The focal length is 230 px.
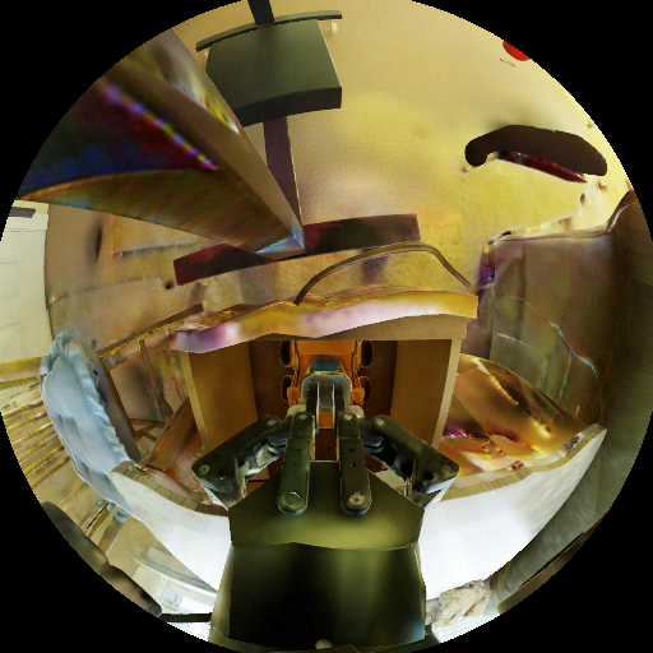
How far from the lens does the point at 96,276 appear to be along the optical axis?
0.632 metres

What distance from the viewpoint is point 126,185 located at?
0.065 m

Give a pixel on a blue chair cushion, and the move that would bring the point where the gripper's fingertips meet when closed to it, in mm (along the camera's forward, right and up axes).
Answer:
(96, 450), offset (67, -445, -190)

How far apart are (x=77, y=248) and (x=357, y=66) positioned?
1.449 m

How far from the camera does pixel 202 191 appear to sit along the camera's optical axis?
106mm

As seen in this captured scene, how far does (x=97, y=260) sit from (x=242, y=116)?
2.759 ft

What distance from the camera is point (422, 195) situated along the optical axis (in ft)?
1.911

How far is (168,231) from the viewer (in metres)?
0.606

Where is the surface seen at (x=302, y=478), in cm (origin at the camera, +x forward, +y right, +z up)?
(8.2, -1.0, -6.4)

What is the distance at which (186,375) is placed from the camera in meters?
0.139

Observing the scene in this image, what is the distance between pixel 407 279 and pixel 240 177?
23.71 inches

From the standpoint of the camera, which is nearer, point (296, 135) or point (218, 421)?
point (218, 421)

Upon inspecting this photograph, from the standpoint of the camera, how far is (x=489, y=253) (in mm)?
579

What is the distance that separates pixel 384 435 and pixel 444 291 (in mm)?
88

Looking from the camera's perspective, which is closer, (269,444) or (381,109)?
(269,444)

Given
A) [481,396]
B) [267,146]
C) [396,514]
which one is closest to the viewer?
[396,514]

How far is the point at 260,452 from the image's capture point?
0.122 m

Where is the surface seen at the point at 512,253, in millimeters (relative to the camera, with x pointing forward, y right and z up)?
(478, 515, 204)
